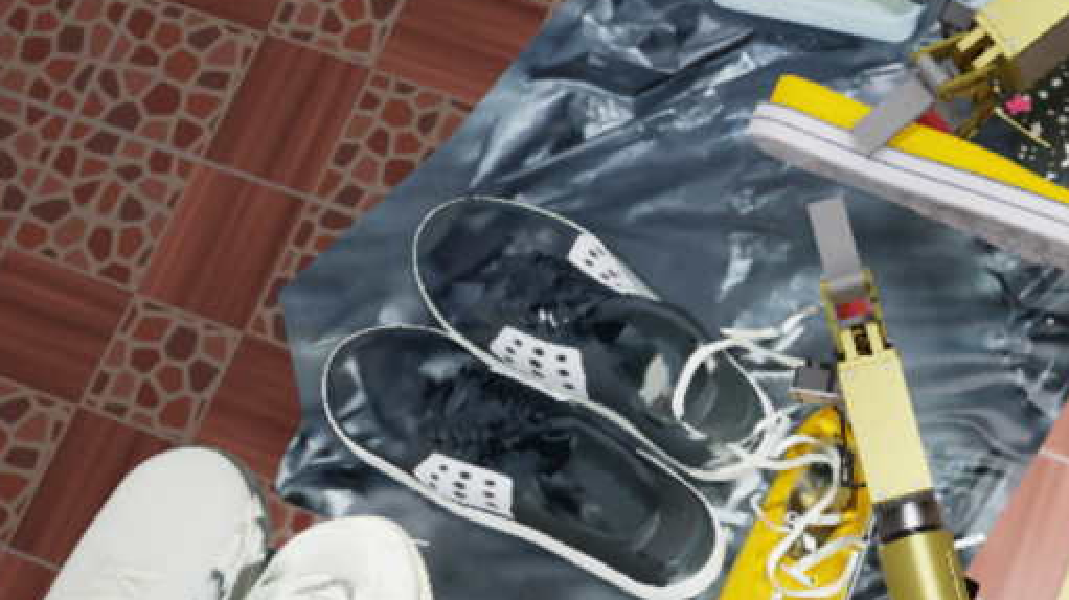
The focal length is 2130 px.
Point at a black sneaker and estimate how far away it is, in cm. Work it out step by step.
Location: (429, 423)
Endpoints: (330, 357), (721, 568)
Span in pixels = √((721 − 330)² + (568 − 357)²) = 444 px
True span ≈ 33.7 cm
Depth = focal length × true span ÷ span in pixels = 2130 × 33.7 ÷ 444 = 161.7 cm
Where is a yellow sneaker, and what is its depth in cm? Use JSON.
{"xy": [1038, 231], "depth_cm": 138.1}
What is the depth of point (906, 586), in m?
1.315
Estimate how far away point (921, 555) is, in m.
1.317
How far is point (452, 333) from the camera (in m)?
1.625
